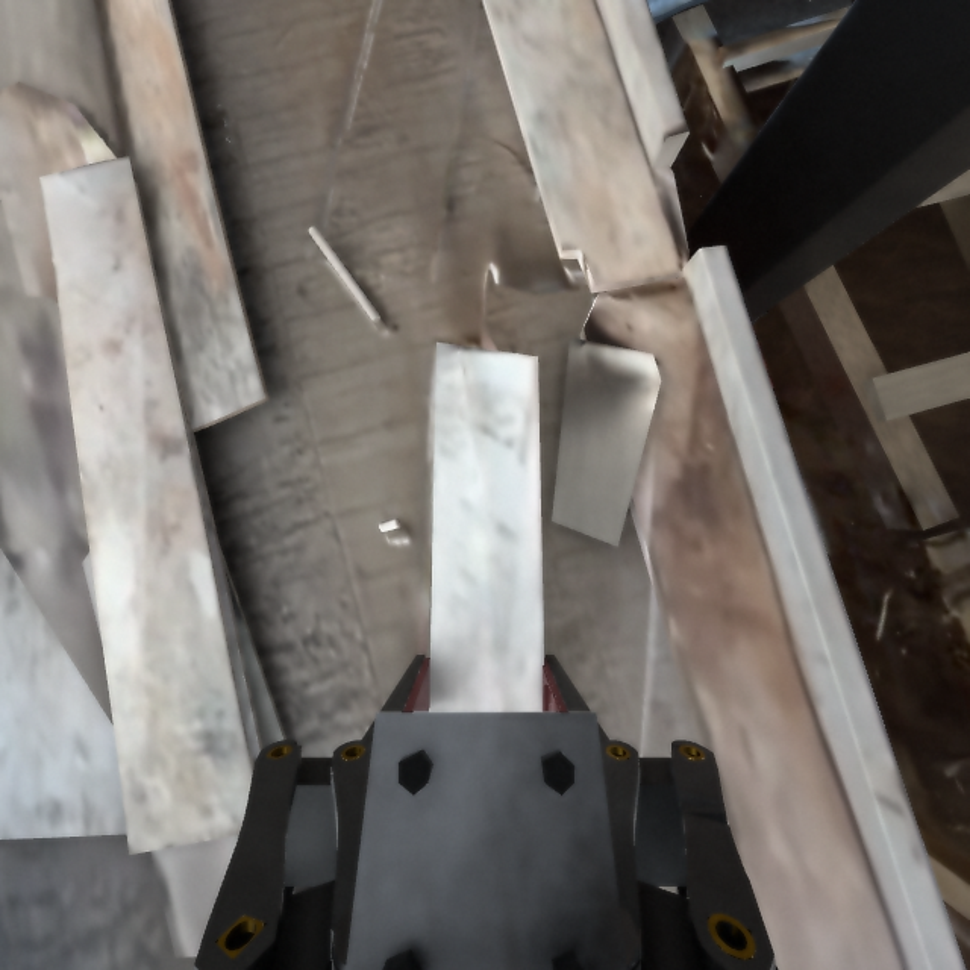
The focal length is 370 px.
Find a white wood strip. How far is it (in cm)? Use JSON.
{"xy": [506, 622], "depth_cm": 16.9}
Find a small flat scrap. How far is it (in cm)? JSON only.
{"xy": [607, 478], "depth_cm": 20.0}
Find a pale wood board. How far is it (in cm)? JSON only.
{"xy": [215, 361], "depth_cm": 20.3}
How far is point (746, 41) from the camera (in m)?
0.919
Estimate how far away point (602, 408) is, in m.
0.201
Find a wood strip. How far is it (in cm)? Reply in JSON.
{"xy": [125, 361], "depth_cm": 19.8}
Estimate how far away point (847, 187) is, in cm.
38.9
